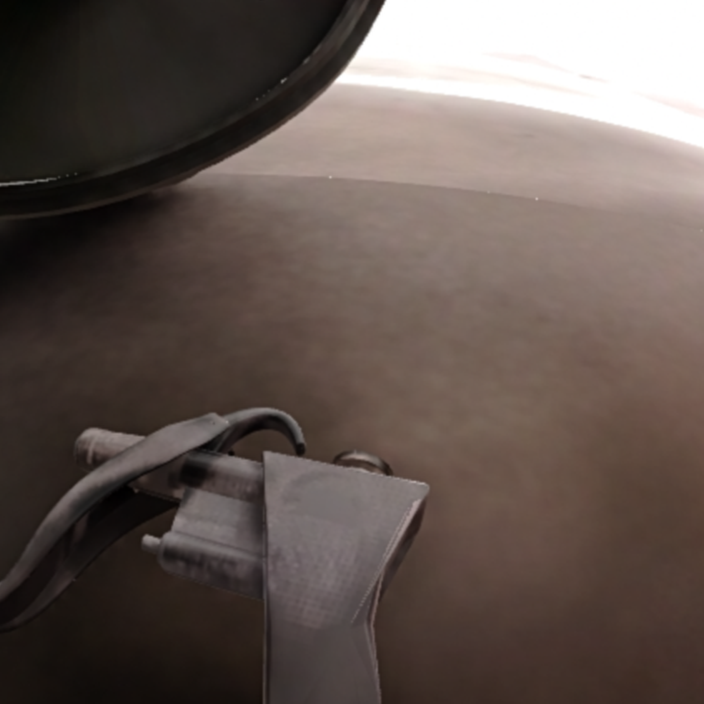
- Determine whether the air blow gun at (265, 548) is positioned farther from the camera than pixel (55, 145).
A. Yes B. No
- B
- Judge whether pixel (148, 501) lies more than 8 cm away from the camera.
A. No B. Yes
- B
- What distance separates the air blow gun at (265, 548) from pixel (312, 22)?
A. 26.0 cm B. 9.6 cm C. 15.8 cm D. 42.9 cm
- A
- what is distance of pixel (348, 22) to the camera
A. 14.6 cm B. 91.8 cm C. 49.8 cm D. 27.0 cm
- D
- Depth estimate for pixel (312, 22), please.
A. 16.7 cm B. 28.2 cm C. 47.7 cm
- B
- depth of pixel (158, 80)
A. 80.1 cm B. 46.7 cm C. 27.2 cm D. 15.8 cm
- C
